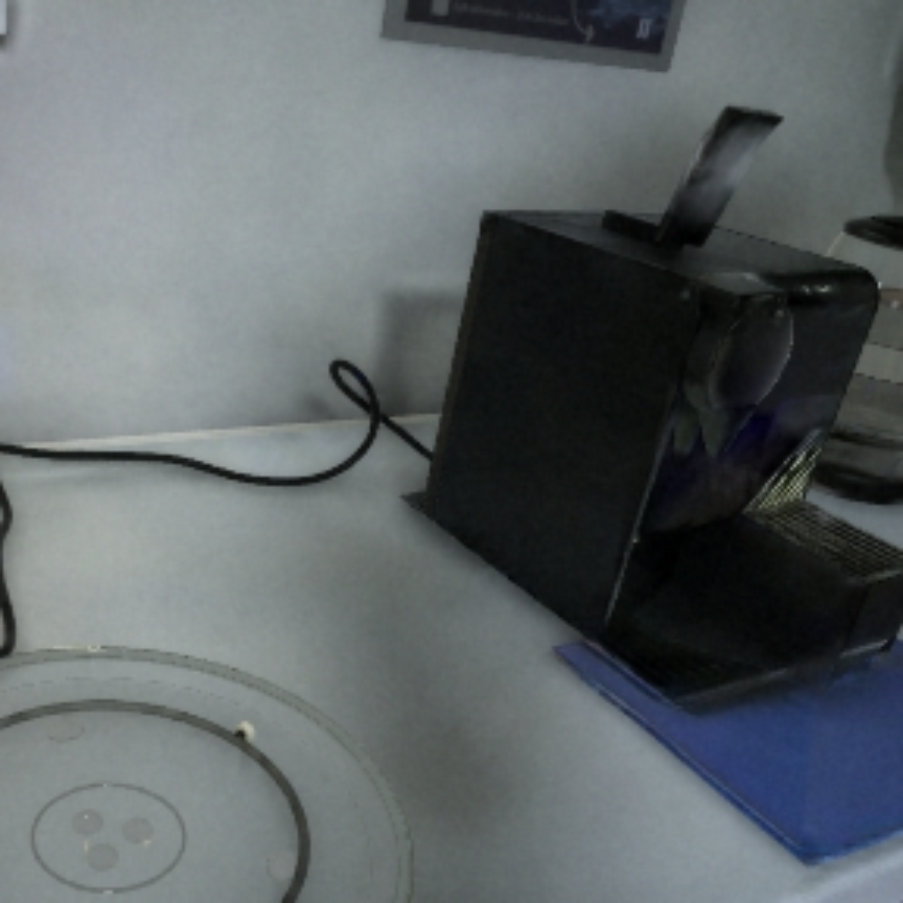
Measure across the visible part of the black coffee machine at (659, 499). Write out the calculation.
Real span ≈ 31.9 cm
Edges: (609, 210), (695, 704)
Span in the image = √((695 − 609)² + (704 − 210)²) = 501 px
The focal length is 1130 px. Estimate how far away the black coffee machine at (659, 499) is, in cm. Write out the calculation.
Depth = focal length × real span / span in the image = 1130 × 31.9 / 501 = 72.0 cm
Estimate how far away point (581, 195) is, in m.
1.049
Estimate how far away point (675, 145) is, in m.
1.080
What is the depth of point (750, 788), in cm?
59.1
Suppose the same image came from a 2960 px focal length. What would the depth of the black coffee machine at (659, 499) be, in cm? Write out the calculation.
Depth = focal length × real span / span in the image = 2960 × 31.9 / 501 = 188.5 cm
